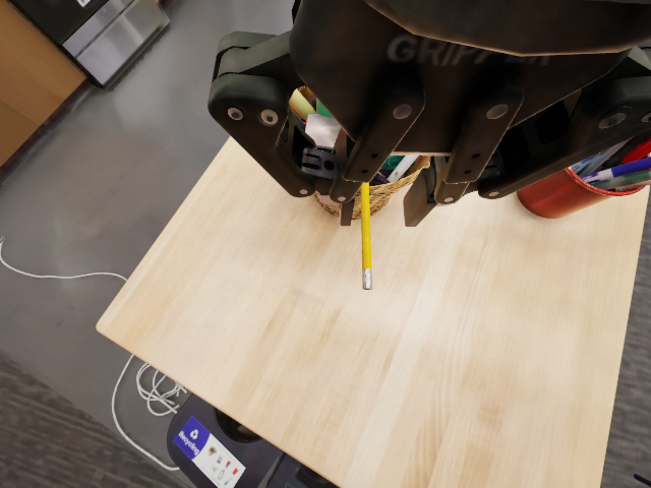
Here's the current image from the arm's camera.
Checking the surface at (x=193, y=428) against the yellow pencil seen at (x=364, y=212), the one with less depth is the yellow pencil seen at (x=364, y=212).
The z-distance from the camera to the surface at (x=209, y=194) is 365mm.
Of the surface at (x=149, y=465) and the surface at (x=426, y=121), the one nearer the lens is the surface at (x=426, y=121).
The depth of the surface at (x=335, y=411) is 279mm.
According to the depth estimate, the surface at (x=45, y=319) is 1325mm from the camera.
